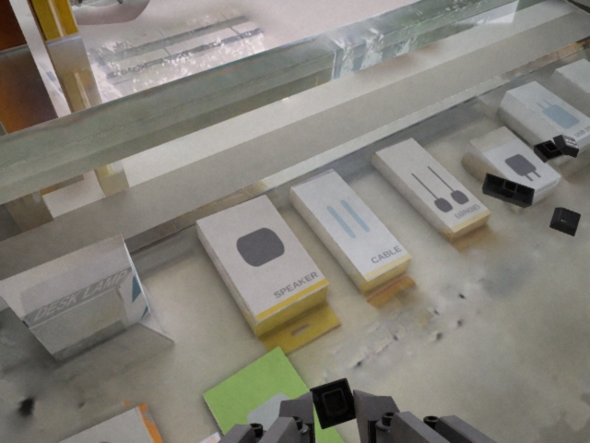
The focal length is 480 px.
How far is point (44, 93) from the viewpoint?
4.143ft

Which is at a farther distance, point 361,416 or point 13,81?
point 13,81

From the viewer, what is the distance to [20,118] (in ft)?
4.18

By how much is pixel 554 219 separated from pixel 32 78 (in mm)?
1266

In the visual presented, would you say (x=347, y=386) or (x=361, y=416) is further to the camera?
(x=347, y=386)

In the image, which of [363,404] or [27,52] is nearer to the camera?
[363,404]

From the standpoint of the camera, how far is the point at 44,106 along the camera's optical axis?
1288 millimetres

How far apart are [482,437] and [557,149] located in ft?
1.08

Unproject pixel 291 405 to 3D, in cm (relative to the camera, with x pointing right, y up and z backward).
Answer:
(-0.1, -6.9, -18.2)

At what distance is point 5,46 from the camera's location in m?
1.13

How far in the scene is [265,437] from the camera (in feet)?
0.44

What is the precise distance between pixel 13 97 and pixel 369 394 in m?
1.32

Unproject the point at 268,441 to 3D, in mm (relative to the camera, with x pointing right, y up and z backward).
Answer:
(-7, -59, -130)

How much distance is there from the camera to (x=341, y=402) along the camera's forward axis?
0.721 ft

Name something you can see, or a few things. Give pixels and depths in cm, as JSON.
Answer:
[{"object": "wide black keycap", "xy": [523, 197], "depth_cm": 36.8}, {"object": "small black keycap", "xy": [552, 151], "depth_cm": 38.8}]

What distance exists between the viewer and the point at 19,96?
4.038 ft

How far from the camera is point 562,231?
350mm

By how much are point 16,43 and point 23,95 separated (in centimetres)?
14.1
